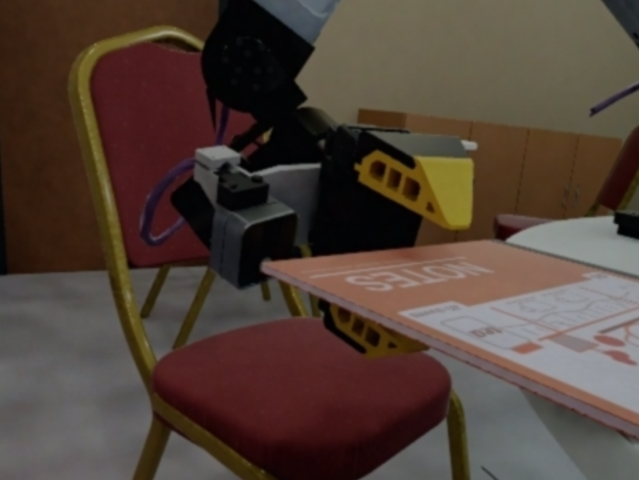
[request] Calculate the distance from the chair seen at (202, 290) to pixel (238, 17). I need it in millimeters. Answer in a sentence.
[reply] The distance of the chair seen at (202, 290) from pixel (238, 17) is about 1645 millimetres.
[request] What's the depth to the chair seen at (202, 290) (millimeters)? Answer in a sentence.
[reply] The estimated depth of the chair seen at (202, 290) from the camera is 1973 millimetres.
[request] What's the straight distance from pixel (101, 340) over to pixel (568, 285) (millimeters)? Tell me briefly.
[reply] Straight-line distance, pixel (101, 340) to pixel (568, 285): 1969 millimetres.
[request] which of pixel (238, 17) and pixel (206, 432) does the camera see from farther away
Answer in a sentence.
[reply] Of pixel (238, 17) and pixel (206, 432), the one farther from the camera is pixel (206, 432).
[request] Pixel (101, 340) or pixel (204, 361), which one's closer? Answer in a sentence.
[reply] Looking at pixel (204, 361) and pixel (101, 340), what sits nearer the lens is pixel (204, 361).
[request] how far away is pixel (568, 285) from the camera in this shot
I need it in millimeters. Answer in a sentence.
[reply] In this image, the depth of pixel (568, 285) is roughly 278 millimetres.
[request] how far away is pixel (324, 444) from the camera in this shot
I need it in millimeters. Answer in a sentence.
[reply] In camera coordinates, pixel (324, 444) has a depth of 719 millimetres.
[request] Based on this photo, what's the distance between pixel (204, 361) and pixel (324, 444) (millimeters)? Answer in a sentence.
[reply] distance from pixel (204, 361) to pixel (324, 444) is roughly 280 millimetres
